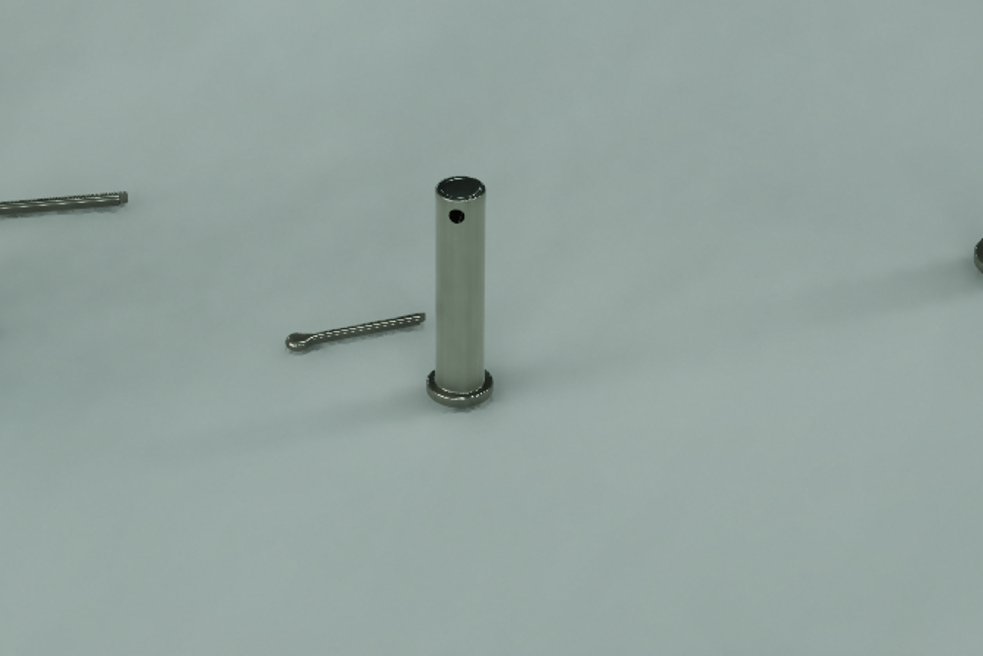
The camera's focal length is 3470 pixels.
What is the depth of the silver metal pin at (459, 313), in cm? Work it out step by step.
Real size ≈ 6.6 cm
Edge pixels: (459, 176), (459, 407)
Size in pixels = 407 - 176 = 231 px
Distance = focal length · real size / size in pixels = 3470 · 6.6 / 231 = 99.1 cm
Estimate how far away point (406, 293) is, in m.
0.993
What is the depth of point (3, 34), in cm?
112.9
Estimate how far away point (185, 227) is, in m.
1.025
